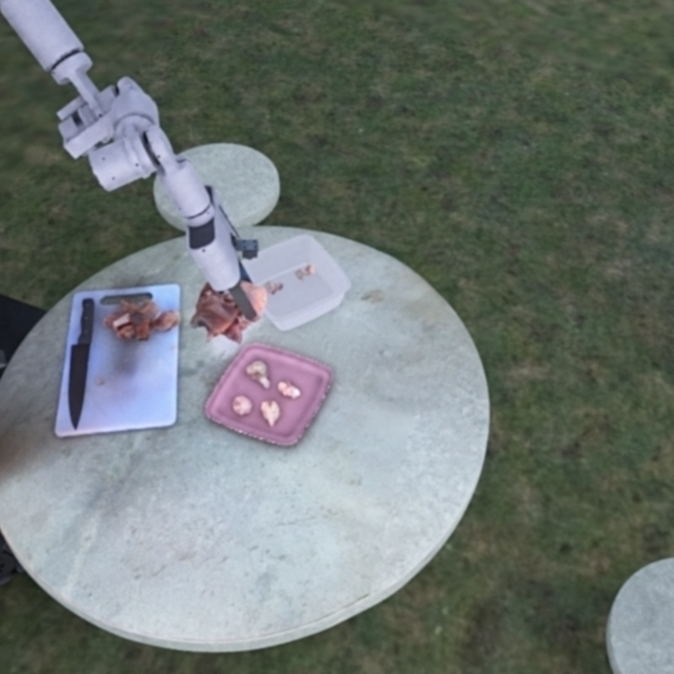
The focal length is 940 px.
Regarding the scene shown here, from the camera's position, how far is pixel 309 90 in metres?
3.055

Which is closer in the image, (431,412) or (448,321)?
(431,412)

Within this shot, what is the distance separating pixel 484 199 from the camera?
2.698 metres

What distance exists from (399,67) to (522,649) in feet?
6.505

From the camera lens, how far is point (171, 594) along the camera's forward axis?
1379 millimetres

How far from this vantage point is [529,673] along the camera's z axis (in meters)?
1.839

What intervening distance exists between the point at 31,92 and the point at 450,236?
147.1cm

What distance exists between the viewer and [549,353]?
2331 mm

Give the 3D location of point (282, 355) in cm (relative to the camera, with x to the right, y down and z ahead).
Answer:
(-9.2, 3.1, 162.8)

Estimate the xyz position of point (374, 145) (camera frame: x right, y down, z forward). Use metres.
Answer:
(0.114, -0.589, 2.865)

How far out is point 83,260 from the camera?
2576mm

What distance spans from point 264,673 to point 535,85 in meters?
2.056

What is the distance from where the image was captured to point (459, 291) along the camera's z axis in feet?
8.108

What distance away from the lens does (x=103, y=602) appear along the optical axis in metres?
1.376

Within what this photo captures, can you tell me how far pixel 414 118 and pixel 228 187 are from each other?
908 millimetres

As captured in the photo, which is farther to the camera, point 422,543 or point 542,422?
point 542,422

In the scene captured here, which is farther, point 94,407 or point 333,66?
point 333,66
